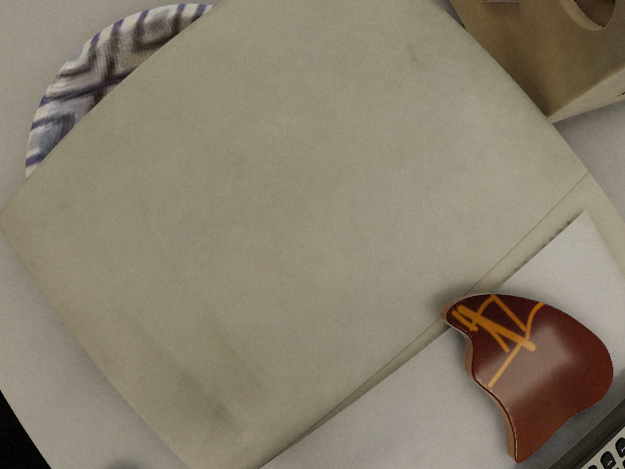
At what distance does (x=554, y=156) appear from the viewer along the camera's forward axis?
0.188 metres

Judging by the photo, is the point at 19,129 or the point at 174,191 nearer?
the point at 174,191

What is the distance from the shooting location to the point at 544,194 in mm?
186

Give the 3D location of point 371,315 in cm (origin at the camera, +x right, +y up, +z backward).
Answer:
(2.5, -3.4, -18.2)

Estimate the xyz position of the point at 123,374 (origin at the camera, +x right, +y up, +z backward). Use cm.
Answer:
(-8.7, -6.2, -18.1)

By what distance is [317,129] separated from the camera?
7.44 inches

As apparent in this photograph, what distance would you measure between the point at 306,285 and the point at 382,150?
6.7 centimetres

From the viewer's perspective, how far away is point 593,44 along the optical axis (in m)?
0.140

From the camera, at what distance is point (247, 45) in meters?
0.193

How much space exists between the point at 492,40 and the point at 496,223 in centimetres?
10.8

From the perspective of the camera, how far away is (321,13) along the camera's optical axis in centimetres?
19.4

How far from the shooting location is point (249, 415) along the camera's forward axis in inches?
7.04

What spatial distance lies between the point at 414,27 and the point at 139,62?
0.476 feet

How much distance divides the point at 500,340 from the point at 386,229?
68 millimetres

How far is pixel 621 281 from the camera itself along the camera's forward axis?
0.589 ft

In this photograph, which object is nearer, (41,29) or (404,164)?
(404,164)
